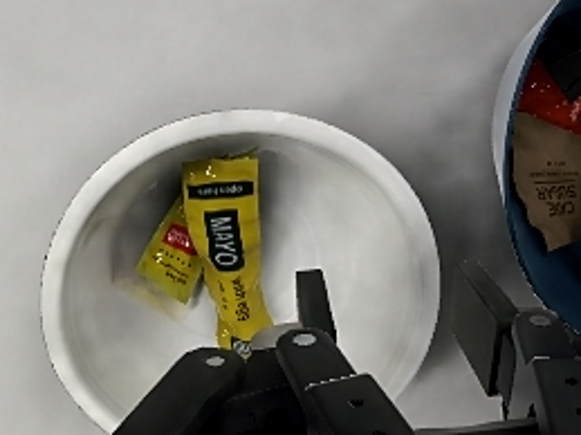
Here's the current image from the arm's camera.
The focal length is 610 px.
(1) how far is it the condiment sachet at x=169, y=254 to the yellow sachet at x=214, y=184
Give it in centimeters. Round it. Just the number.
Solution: 4
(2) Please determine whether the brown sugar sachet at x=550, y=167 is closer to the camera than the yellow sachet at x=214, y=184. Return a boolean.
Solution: False
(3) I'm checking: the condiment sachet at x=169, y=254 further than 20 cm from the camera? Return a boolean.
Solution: True
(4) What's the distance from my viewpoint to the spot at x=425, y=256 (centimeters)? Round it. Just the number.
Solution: 23
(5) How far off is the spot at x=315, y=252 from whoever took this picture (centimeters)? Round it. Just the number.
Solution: 27
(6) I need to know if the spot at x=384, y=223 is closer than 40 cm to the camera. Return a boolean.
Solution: True
